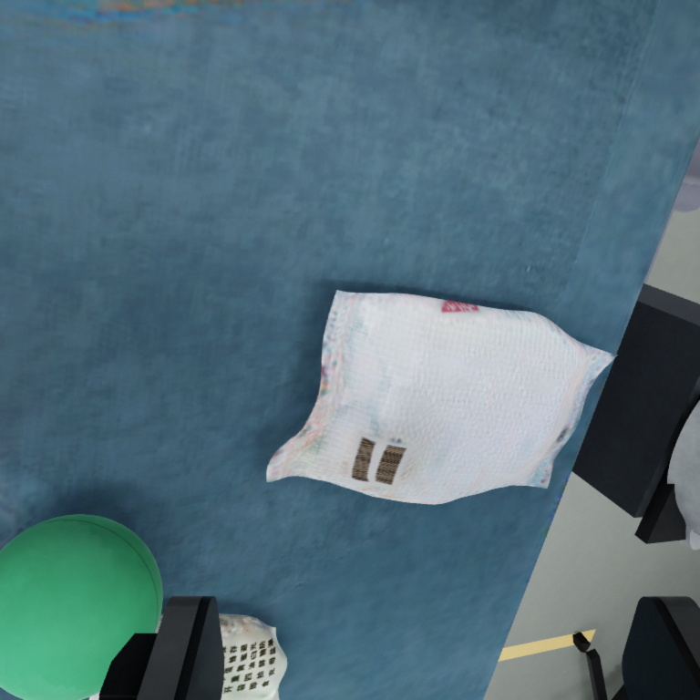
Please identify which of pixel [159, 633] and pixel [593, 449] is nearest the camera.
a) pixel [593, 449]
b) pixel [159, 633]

b

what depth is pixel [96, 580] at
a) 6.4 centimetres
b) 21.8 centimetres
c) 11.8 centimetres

b

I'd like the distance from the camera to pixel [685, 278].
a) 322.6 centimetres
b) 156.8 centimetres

b

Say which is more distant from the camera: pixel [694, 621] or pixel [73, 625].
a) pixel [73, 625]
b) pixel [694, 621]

a

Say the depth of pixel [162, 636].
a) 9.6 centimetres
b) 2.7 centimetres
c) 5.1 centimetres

a

